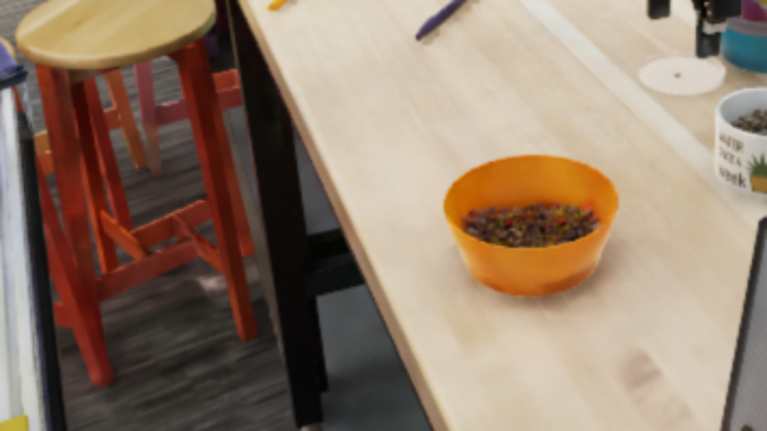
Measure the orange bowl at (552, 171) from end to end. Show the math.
Actual size ≈ 10.8 cm
Opposite edges: (448, 226), (611, 226)
Size in pixels = 611 - 448 = 163 px
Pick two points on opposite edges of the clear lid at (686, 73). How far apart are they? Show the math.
Actual size ≈ 8.0 cm
Opposite edges: (637, 73), (726, 73)
Size in pixels = 726 - 637 = 89 px
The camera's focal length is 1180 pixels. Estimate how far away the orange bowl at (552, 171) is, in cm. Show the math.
Depth = focal length · actual size / size in pixels = 1180 · 10.8 / 163 = 78.2 cm
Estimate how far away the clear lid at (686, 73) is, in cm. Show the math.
Depth = focal length · actual size / size in pixels = 1180 · 8.0 / 89 = 106.1 cm
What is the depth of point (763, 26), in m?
1.029
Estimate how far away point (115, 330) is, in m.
2.284
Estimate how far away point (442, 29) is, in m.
1.181
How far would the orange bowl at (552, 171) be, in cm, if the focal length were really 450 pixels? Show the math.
Depth = focal length · actual size / size in pixels = 450 · 10.8 / 163 = 29.8 cm
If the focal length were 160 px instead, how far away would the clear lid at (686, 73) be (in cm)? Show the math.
Depth = focal length · actual size / size in pixels = 160 · 8.0 / 89 = 14.4 cm
